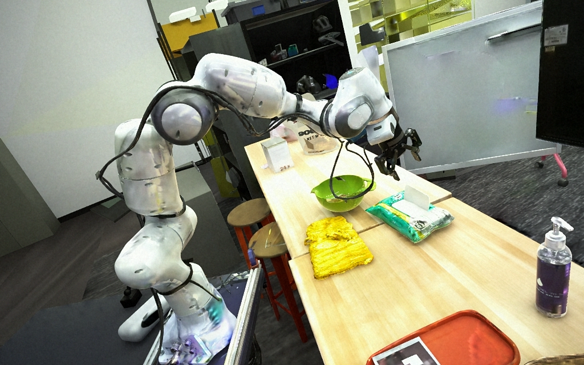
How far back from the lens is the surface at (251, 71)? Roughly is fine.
Approximately 59 cm.
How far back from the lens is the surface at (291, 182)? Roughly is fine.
Approximately 150 cm.
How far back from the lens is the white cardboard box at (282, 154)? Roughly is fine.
Approximately 165 cm.
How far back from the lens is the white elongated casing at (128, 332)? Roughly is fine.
Approximately 94 cm.
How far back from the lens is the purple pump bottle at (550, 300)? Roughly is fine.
Approximately 56 cm.
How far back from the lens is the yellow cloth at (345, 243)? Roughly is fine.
Approximately 93 cm.
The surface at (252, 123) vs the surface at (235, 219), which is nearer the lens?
The closer one is the surface at (235, 219).
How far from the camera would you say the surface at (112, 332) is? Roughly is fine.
Close to 104 cm.
